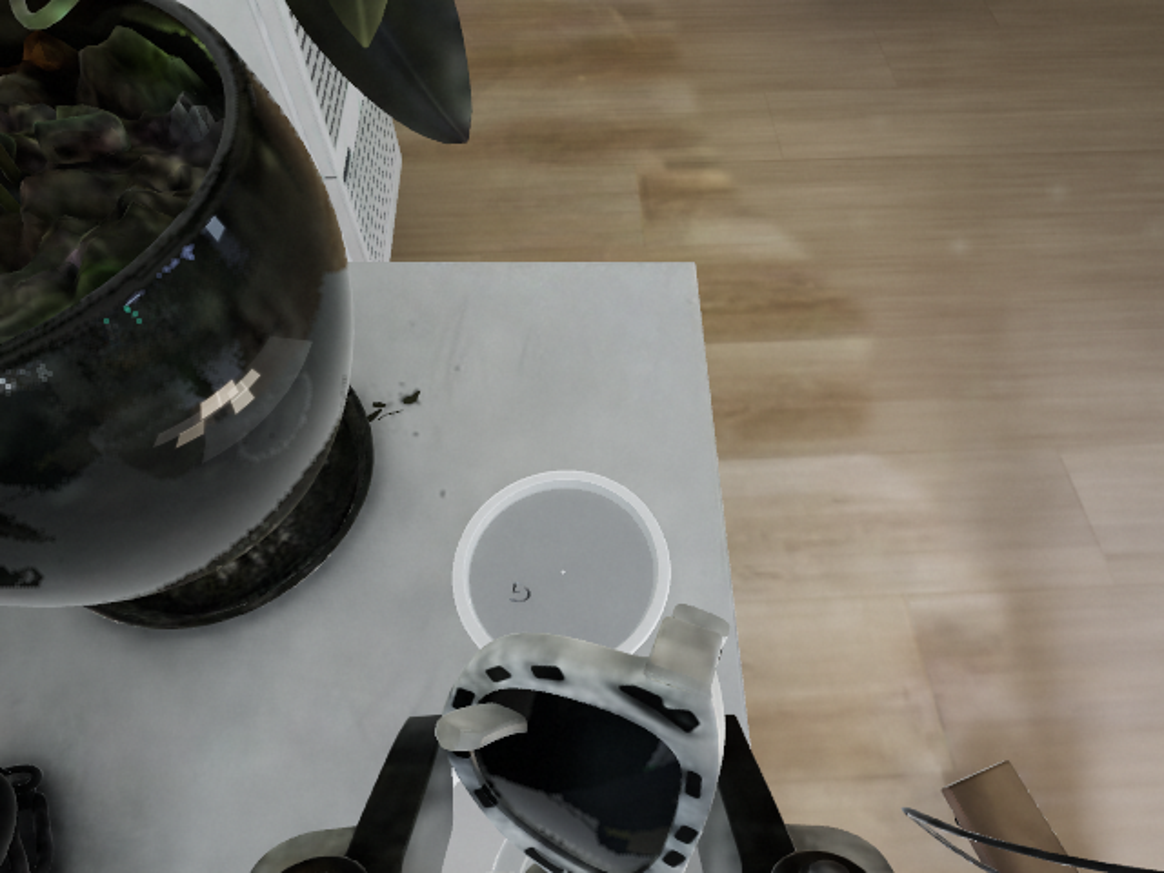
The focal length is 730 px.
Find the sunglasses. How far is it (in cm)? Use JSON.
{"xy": [513, 732], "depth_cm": 10.6}
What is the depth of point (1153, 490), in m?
1.114
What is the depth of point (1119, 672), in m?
0.974
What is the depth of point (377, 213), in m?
1.151
